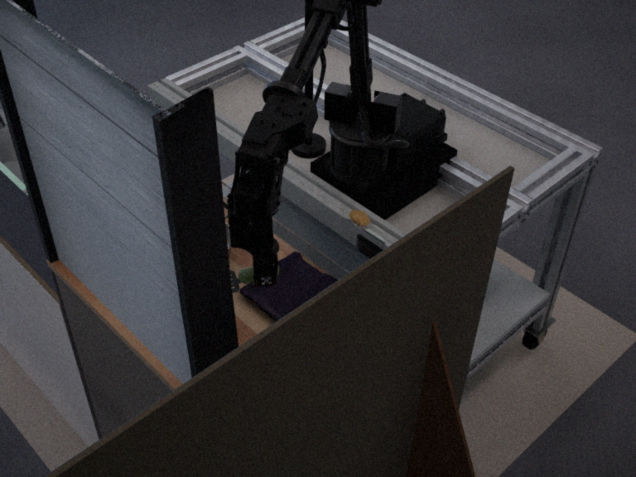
Find the depth of the spot at <89, 49>. Measure in meters.
2.53 m

Is the spot at <192, 89> less than 1 m out from the lens? Reply YES or NO.
NO

How far does the spot at <628, 421> lie from the point of view of this shot in meters?
1.51 m

Depth estimate for the spot at <412, 103>, please. Measure in meters.
1.27 m

From this vantage point, how far off is the spot at <598, 252> in meters?
1.86 m

